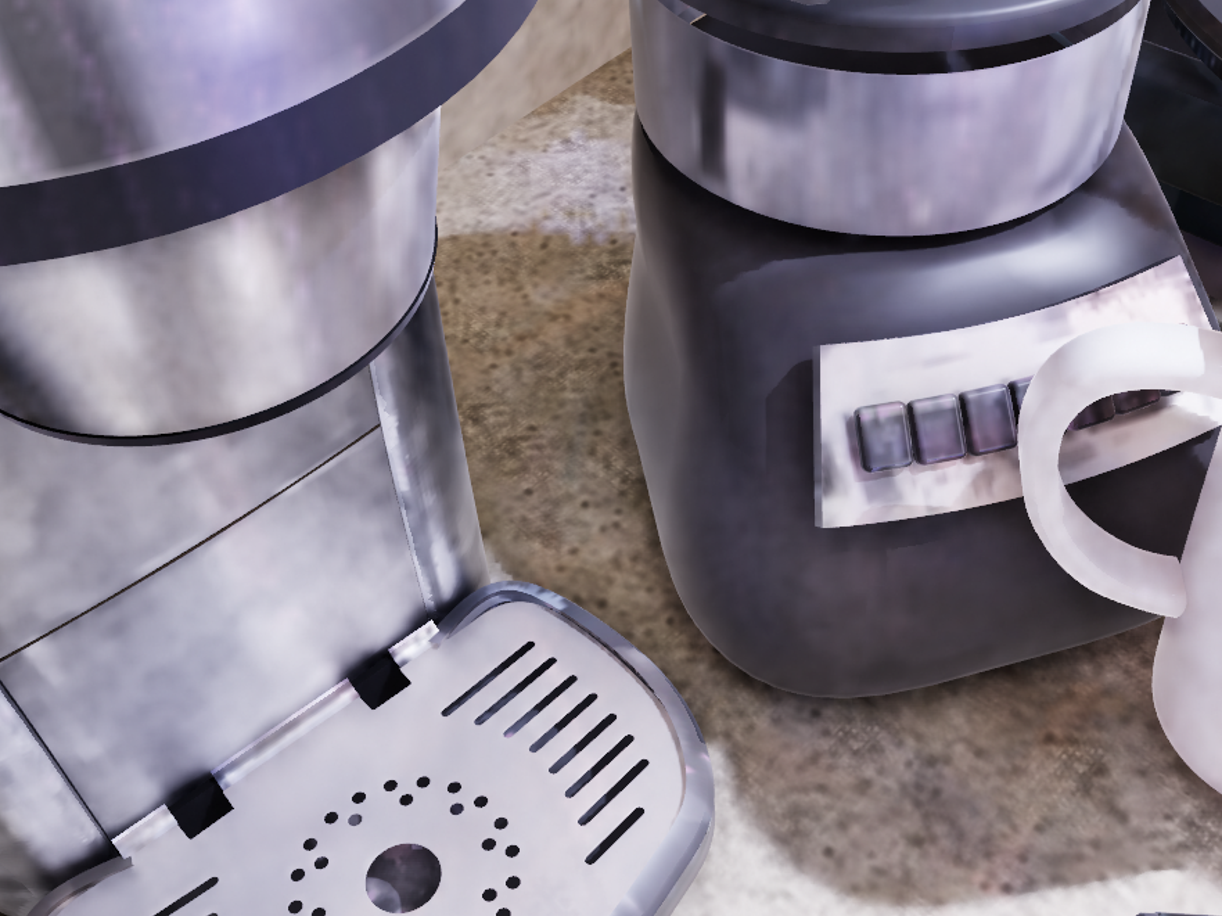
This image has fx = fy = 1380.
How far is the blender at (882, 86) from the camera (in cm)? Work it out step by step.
Physical span ≈ 12.2 cm
Edge pixels: (634, 86), (1130, 86)
Span in the image = 1130 − 634 = 496 px
Depth = focal length × physical span / span in the image = 1380 × 12.2 / 496 = 33.9 cm
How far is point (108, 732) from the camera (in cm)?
31.1
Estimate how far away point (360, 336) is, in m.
0.166
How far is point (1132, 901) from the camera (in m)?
0.335
